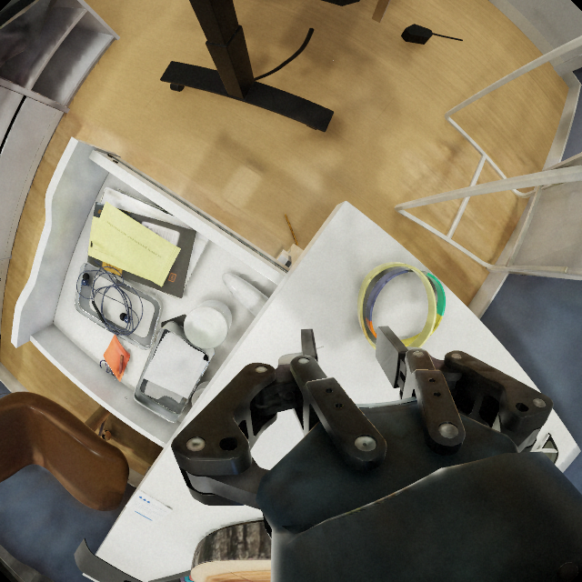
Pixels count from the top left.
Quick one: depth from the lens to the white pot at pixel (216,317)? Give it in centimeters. Somewhere near 31.7cm.
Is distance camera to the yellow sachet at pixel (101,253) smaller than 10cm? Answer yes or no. No
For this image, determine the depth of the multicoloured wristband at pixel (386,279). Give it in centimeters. 19.5cm or so.
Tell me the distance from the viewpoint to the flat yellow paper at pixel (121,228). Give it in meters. Approximately 0.310m.
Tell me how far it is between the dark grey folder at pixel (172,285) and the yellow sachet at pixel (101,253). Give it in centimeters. It's about 11.9cm.
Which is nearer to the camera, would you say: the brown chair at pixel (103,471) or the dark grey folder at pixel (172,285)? The dark grey folder, I think.
